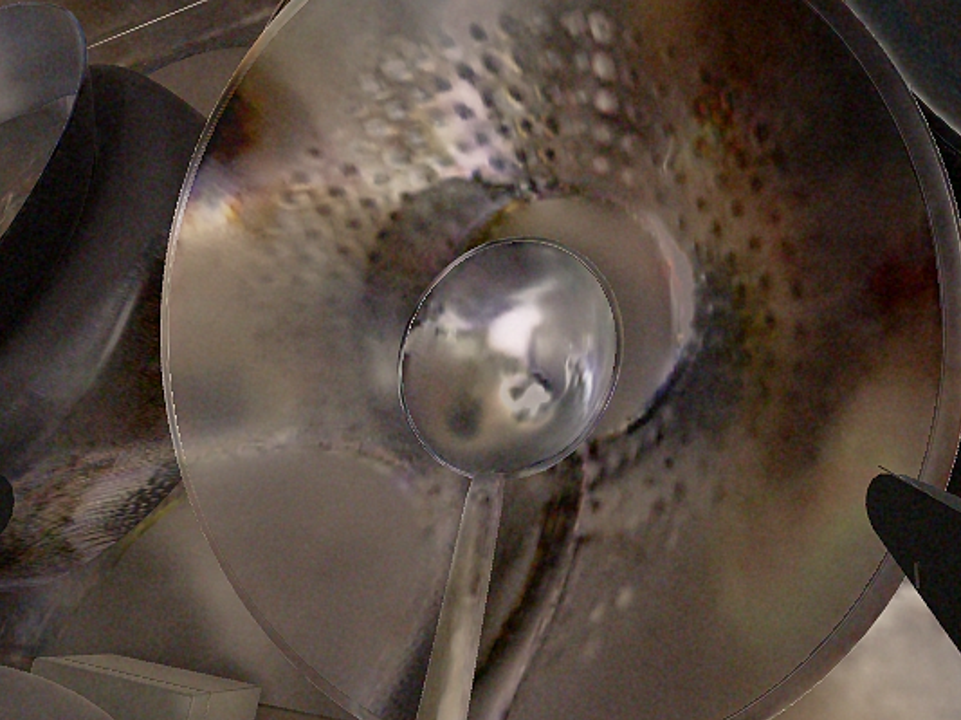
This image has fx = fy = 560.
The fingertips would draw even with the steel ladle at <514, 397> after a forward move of 199 millimeters.
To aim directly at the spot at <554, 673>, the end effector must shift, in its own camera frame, down.
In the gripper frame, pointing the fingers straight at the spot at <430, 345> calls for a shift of 20 millimeters to the left and 66 millimeters down.
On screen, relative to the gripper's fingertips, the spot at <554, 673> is lower.
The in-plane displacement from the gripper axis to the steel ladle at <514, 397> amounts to 26 millimeters to the right and 89 millimeters down.
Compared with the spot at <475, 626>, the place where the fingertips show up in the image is higher.
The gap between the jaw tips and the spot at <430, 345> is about 227 millimeters.
